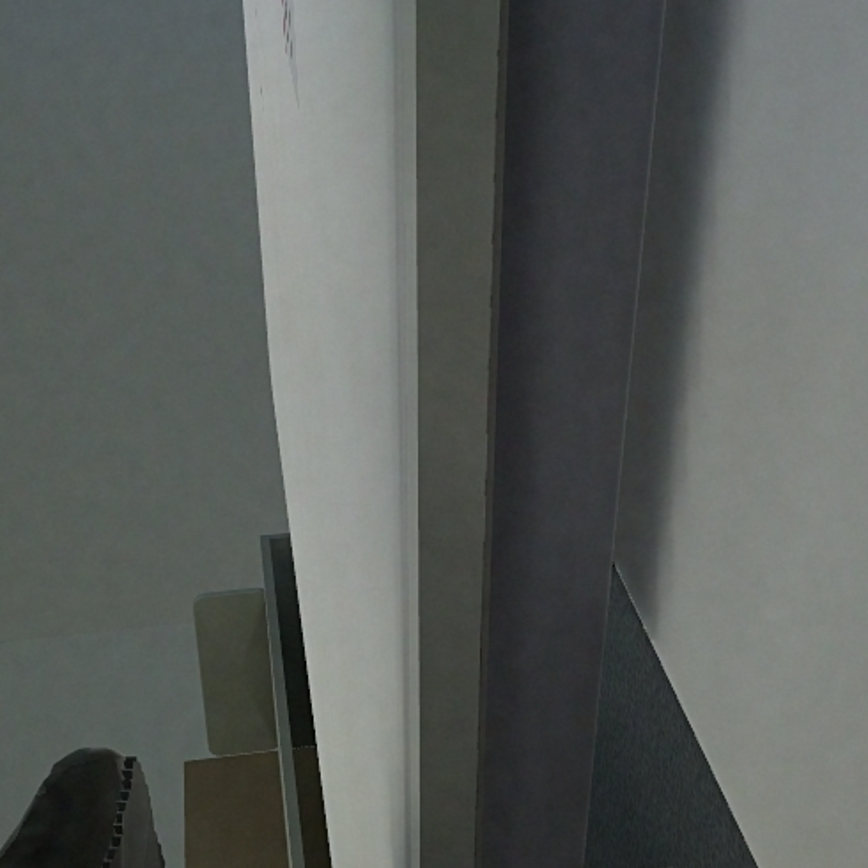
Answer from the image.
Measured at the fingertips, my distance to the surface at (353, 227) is 0.04 m.
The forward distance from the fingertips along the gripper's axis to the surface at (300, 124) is 0.06 m.
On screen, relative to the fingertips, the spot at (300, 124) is higher.
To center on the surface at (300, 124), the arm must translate left.
